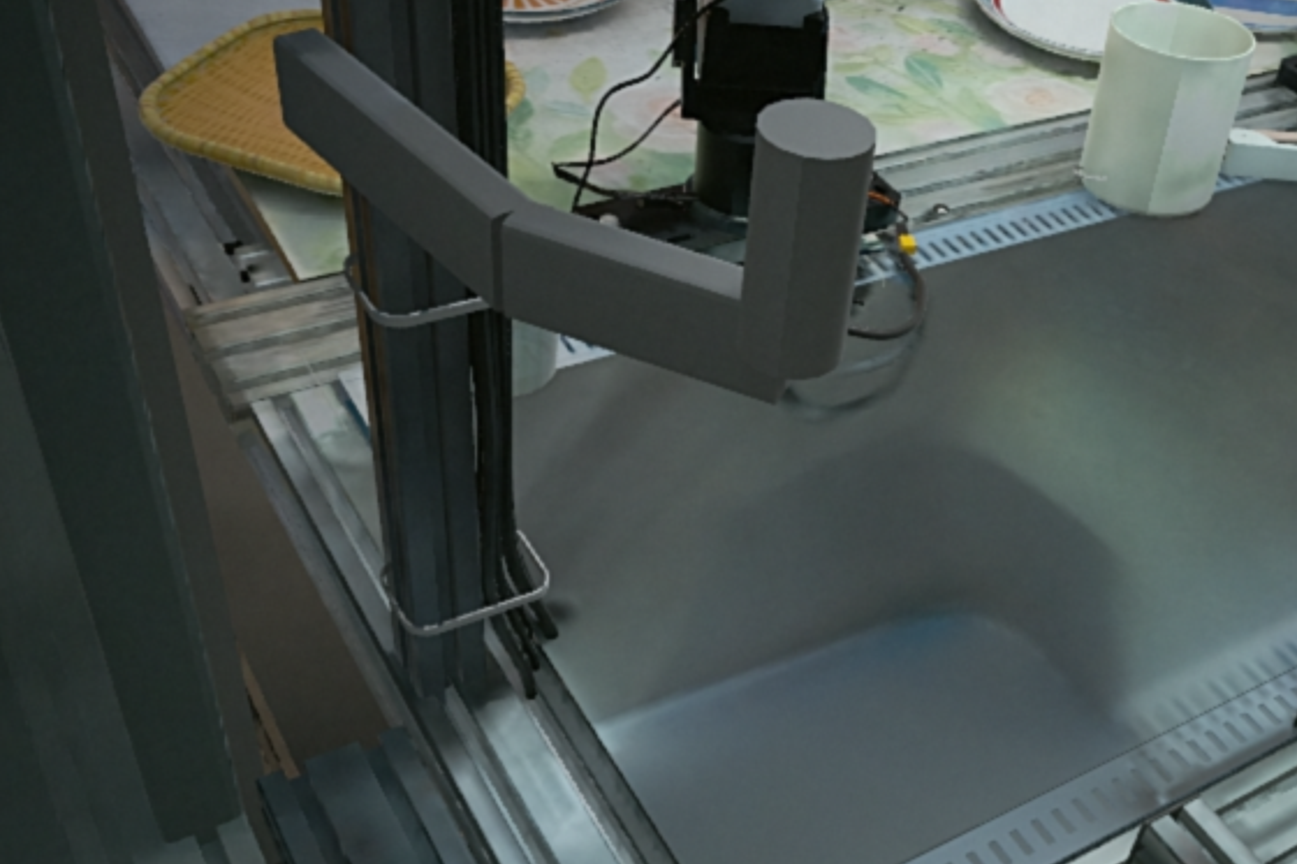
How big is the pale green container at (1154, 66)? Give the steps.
Real size ~ 14.4 cm
Edges: (1137, 212), (1189, 5)
Size in pixels = sqrt((1189 - 1137)**2 + (212 - 5)**2) = 213 px
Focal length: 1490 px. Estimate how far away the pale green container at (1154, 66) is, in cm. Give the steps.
Depth = focal length * real size / size in pixels = 1490 * 14.4 / 213 = 100.7 cm
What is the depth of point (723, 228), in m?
0.884
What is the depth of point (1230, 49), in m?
0.988
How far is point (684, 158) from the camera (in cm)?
97.9
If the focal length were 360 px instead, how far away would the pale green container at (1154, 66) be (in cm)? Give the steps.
Depth = focal length * real size / size in pixels = 360 * 14.4 / 213 = 24.3 cm
